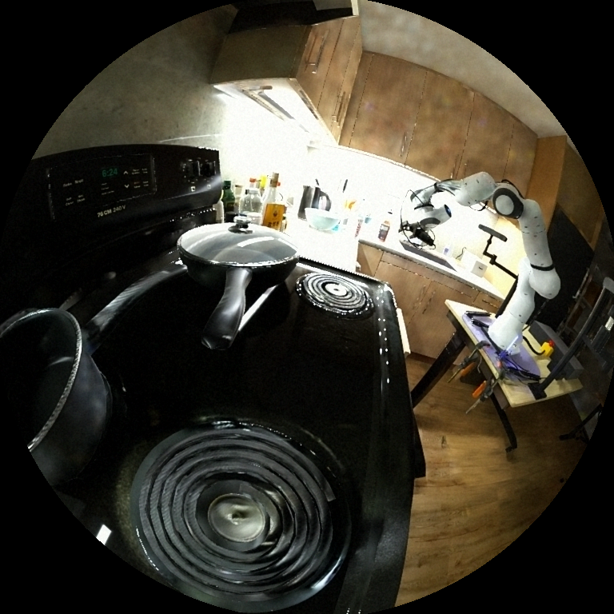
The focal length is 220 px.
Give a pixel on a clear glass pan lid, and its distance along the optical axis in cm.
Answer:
(242,240), 37.8 cm

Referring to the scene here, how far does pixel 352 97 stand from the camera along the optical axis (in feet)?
3.298

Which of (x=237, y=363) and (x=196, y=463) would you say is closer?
(x=196, y=463)

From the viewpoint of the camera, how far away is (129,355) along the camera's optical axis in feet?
0.740

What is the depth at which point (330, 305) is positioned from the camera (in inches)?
16.64

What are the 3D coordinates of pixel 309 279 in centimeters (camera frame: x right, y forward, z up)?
(0.7, 50.3, 6.5)

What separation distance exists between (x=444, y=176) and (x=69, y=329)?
191.3 centimetres

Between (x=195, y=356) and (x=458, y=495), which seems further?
(x=458, y=495)

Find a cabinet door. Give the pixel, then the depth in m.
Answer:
[443,125], 0.941 m

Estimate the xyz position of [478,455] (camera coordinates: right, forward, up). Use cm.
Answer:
(125.1, 94.5, -108.2)

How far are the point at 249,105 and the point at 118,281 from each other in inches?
33.69

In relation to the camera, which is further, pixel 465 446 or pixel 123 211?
pixel 465 446

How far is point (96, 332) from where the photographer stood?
143 mm

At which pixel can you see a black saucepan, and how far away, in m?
(81, 393), 0.101 m

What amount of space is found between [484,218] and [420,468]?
2.097 metres

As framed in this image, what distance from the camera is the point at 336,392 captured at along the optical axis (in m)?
0.267

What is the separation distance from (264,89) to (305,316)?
83.3 cm

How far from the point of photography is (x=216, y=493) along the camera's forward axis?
5.93 inches

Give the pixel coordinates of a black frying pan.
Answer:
[221, 321]

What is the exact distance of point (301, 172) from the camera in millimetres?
1613

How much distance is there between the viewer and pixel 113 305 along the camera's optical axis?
0.166 m
